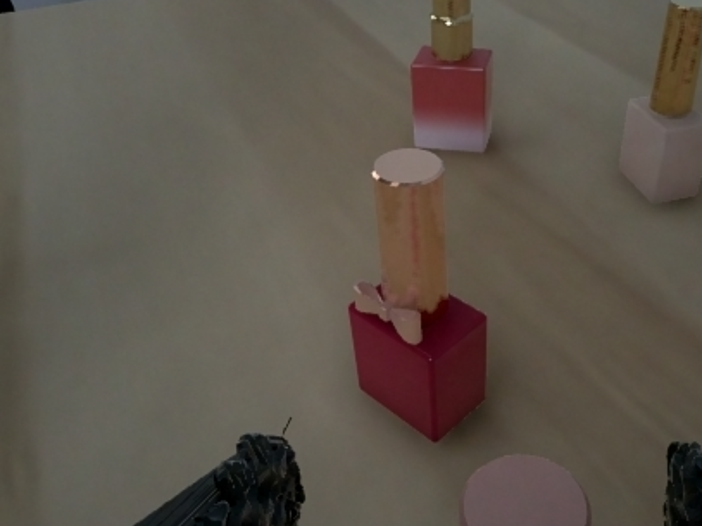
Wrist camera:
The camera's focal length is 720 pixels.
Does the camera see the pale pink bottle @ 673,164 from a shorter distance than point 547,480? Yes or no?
no
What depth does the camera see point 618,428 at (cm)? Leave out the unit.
18.7
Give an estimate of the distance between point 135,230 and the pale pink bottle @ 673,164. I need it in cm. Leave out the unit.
20.5
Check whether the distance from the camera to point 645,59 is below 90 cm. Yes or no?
yes
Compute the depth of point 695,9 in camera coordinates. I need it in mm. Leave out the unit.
229
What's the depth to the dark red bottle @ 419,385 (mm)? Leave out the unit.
180
